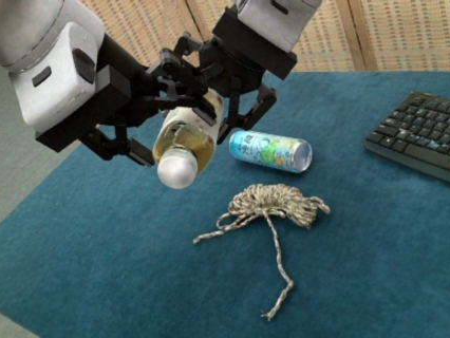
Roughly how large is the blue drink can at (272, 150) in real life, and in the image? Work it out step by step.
True span ≈ 15.5 cm
Endpoints: (229, 143), (311, 158)
Apparent span = √((311 - 229)² + (158 - 143)²) = 83 px
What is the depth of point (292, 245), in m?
0.762
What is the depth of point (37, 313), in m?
0.861
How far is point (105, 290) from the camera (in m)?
0.840
